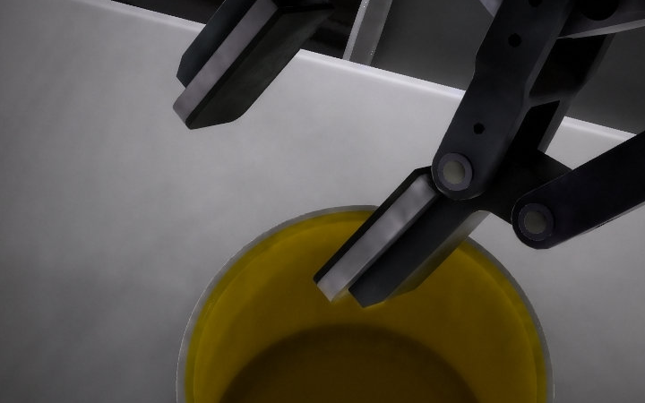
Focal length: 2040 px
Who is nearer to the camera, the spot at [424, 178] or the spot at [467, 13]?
The spot at [424, 178] is closer.
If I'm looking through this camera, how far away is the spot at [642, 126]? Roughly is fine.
Approximately 31 in.
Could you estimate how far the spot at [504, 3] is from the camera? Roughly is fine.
15 in.
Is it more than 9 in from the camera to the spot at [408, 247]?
yep
